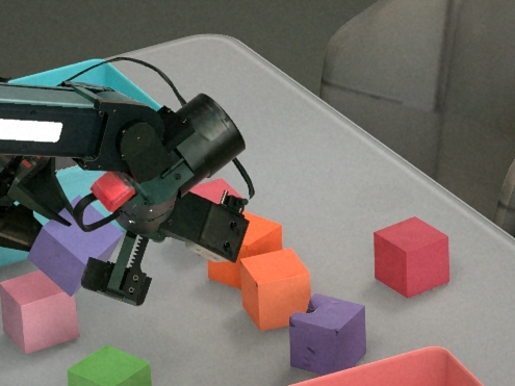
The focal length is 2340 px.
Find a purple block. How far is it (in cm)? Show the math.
Location: (322, 348)
Opposite edges: (289, 334), (366, 334)
Apparent size = 366 - 289 = 77 px
True size ≈ 8.3 cm
Distance from the camera = focal length * true size / apparent size = 2340 * 8.3 / 77 = 252.2 cm
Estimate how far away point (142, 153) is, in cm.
198.0
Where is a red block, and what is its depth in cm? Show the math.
Location: (413, 241)
Opposite edges: (410, 218), (413, 296)
Apparent size = sqrt((413 - 410)^2 + (296 - 218)^2) = 78 px
True size ≈ 9.0 cm
Distance from the camera = focal length * true size / apparent size = 2340 * 9.0 / 78 = 270.0 cm
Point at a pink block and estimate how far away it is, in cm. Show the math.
Location: (44, 323)
Opposite edges: (26, 273), (49, 346)
Apparent size = sqrt((49 - 26)^2 + (346 - 273)^2) = 77 px
True size ≈ 8.3 cm
Distance from the camera = focal length * true size / apparent size = 2340 * 8.3 / 77 = 252.2 cm
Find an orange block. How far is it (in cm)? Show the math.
Location: (261, 280)
Opposite edges: (268, 253), (283, 326)
Apparent size = sqrt((283 - 268)^2 + (326 - 253)^2) = 75 px
True size ≈ 8.2 cm
Distance from the camera = focal length * true size / apparent size = 2340 * 8.2 / 75 = 255.8 cm
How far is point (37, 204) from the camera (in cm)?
227.1
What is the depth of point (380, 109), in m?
3.09
